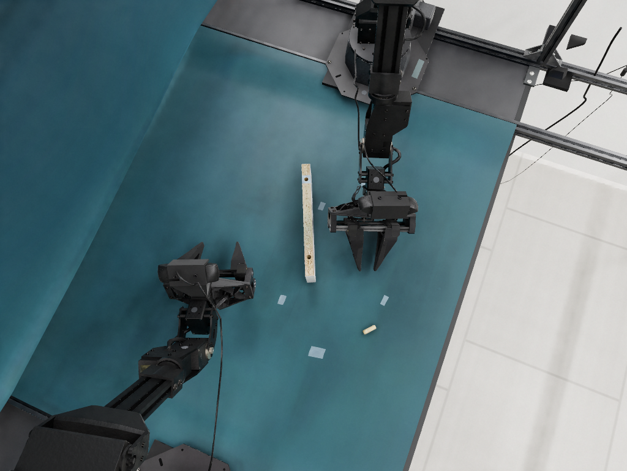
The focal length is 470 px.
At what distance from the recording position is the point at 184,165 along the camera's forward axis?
0.983 m

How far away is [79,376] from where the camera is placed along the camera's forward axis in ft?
2.811

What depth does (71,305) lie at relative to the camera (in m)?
0.904

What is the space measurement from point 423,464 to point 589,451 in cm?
50.8

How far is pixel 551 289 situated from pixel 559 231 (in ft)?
0.704

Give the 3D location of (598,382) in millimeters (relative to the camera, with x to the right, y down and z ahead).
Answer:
(904, 467, 1497)

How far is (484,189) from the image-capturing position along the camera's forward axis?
933mm

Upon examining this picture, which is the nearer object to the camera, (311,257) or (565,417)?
(311,257)

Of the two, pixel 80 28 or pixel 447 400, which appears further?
pixel 447 400

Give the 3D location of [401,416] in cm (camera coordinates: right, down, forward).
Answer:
(15.3, 31.2, 81.4)

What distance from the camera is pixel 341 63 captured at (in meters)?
1.010

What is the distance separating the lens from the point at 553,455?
1441 mm

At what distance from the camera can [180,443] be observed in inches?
31.73

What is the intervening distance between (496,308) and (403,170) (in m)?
0.852

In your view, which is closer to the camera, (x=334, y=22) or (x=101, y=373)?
(x=101, y=373)

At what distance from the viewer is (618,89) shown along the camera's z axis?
0.980 m

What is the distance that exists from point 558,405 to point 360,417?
38.64 inches

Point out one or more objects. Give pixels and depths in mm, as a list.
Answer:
- wooden board (308, 212): 879 mm
